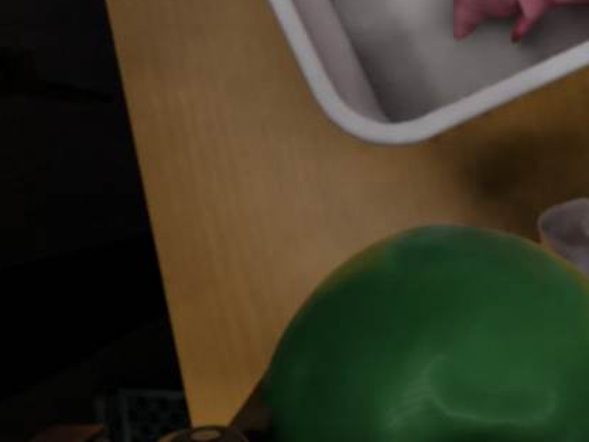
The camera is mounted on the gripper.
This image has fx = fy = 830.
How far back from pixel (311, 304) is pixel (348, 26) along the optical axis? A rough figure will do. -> 0.24 m
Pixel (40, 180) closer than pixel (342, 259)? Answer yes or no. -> no
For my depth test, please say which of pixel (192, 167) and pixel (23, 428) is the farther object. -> pixel (23, 428)
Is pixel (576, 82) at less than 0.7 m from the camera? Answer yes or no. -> yes
